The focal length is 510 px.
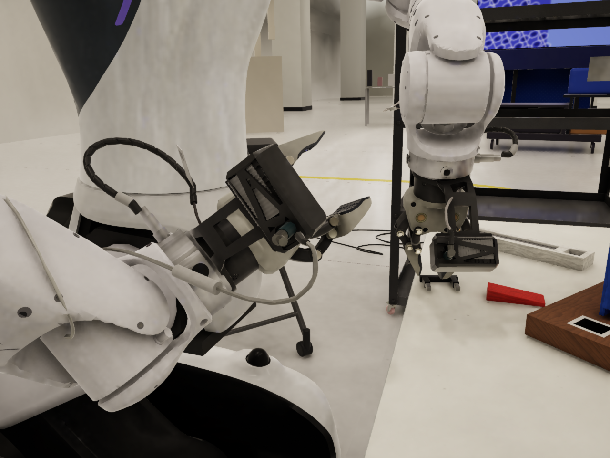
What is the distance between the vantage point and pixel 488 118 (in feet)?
1.78

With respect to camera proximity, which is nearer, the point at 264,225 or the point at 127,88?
the point at 264,225

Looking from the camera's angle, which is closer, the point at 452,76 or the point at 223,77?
the point at 452,76

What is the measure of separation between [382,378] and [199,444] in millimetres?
778

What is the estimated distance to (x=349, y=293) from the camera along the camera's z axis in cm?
217.8

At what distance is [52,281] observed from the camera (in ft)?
1.03

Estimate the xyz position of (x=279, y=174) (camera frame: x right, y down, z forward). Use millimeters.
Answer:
(-17, -35, 327)

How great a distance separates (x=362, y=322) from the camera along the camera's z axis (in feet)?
6.30

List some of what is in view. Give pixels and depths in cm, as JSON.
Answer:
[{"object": "chair", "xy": [304, 350], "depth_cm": 166.3}, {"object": "wedge", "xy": [498, 296], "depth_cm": 63.5}]

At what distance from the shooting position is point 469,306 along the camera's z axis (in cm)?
62.8

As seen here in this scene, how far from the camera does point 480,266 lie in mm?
528

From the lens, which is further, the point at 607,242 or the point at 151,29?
the point at 607,242

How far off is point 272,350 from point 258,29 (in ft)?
4.16

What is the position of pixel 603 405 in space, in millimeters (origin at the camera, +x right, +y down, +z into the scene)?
(257, 152, 435)

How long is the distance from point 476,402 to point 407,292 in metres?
1.64

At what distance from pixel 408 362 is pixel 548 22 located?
1.90 meters

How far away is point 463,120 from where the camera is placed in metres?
0.55

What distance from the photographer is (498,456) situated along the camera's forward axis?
1.245 ft
